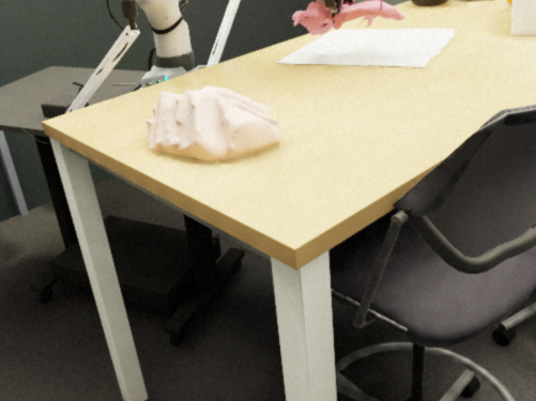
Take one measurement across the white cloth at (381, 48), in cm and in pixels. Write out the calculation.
Physical size ≈ 41.8 cm
Edge pixels: (300, 48), (442, 48)
Size in the image = 442 - 300 = 142 px
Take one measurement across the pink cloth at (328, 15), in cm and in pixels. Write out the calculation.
Physical size ≈ 25.4 cm
Edge pixels: (294, 22), (390, 4)
Size in the image = √((390 - 294)² + (22 - 4)²) = 98 px
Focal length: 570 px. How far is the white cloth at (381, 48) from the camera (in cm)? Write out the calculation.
Depth = focal length · physical size / size in the image = 570 · 41.8 / 142 = 167.8 cm
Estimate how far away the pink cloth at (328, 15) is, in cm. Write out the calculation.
Depth = focal length · physical size / size in the image = 570 · 25.4 / 98 = 147.7 cm
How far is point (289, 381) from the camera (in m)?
0.95
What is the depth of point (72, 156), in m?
1.46
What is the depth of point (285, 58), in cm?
169.0
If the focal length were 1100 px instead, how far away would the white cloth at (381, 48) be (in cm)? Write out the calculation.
Depth = focal length · physical size / size in the image = 1100 · 41.8 / 142 = 323.8 cm
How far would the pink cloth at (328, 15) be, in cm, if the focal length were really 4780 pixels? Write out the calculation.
Depth = focal length · physical size / size in the image = 4780 · 25.4 / 98 = 1238.9 cm
